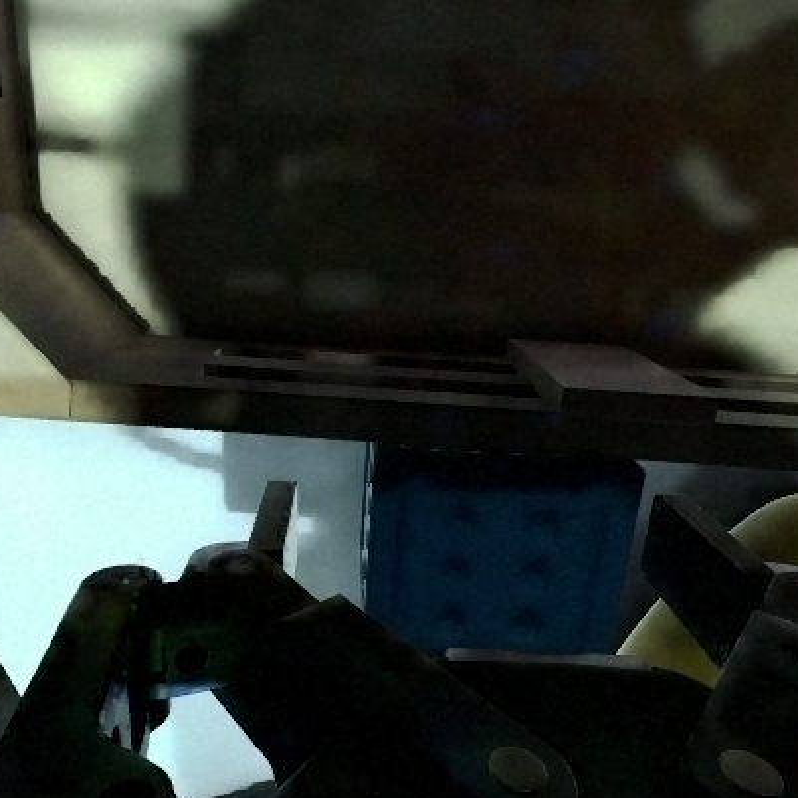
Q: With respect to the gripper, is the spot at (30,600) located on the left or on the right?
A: From what I can see, left.
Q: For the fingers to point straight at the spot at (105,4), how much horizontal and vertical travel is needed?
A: Adjust 89 millimeters to the left and 119 millimeters up.
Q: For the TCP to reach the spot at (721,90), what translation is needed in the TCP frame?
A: Head 56 millimeters to the right, 100 millimeters up and 16 millimeters forward.
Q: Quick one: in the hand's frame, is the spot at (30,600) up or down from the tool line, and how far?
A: It's 49 millimeters down.
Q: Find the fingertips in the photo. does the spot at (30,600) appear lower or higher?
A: The spot at (30,600) is lower in the photo.
